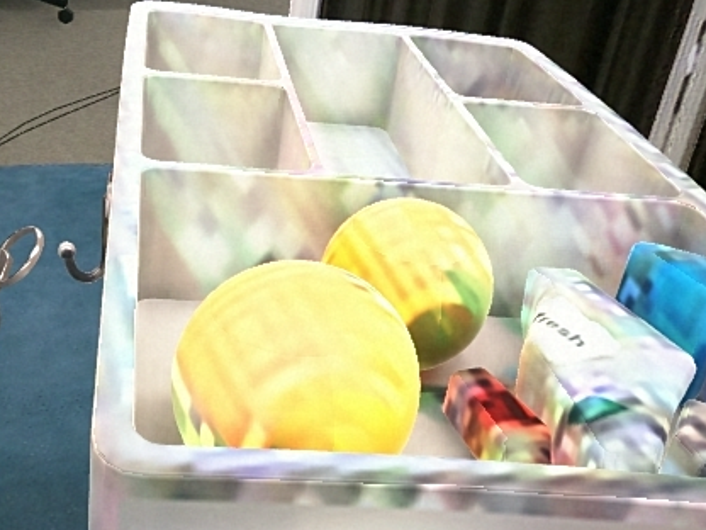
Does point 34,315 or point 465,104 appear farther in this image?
point 34,315

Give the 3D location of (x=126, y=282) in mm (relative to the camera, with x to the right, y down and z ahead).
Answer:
(-36, 3, 148)

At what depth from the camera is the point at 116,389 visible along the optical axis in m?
0.124

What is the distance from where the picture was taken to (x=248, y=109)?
24.3cm

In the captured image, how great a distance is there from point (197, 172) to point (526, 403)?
0.079 m

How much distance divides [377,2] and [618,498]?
104.2cm

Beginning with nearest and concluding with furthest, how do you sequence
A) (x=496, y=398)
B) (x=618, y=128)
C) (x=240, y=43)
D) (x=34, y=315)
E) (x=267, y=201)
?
(x=496, y=398)
(x=267, y=201)
(x=618, y=128)
(x=240, y=43)
(x=34, y=315)

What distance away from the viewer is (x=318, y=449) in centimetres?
13.3

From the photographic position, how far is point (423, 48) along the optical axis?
300mm

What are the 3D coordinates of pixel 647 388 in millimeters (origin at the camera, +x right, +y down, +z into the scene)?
(51, 21, 167)

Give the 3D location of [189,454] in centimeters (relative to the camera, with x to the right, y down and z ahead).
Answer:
(-2.0, 2.3, 11.5)

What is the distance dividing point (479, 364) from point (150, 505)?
0.324 ft

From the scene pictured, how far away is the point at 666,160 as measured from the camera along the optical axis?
22.6 centimetres

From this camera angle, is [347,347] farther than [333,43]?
No

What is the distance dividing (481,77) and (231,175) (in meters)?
0.139

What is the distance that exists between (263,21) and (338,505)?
0.203m

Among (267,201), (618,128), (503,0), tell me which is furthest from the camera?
(503,0)

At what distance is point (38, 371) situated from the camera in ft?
1.682

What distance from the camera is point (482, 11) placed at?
104.8 cm

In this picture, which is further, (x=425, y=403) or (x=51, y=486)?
(x=51, y=486)

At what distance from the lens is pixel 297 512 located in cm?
11.7

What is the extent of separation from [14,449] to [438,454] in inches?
13.53

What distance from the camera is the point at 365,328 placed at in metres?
0.138
